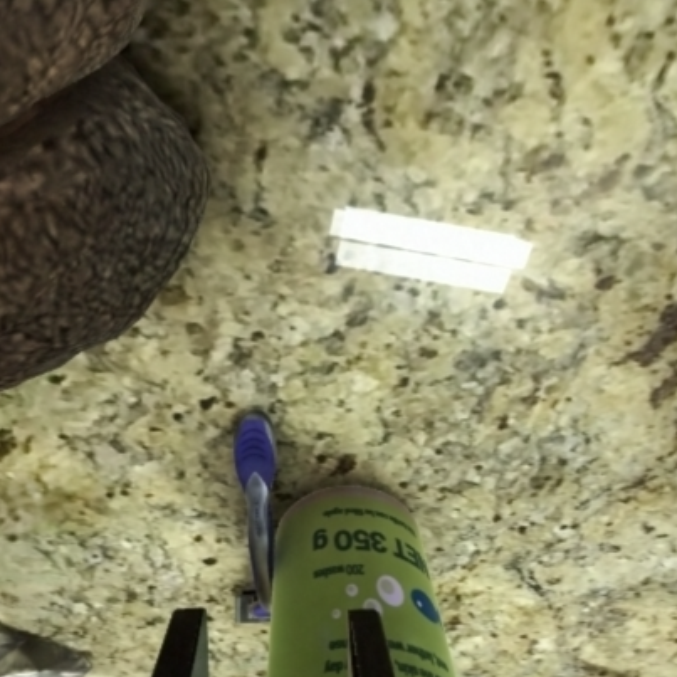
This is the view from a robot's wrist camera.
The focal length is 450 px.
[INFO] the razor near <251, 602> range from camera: 9.6 inches
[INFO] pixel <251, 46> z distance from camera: 4.6 inches
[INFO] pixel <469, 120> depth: 5.3 inches
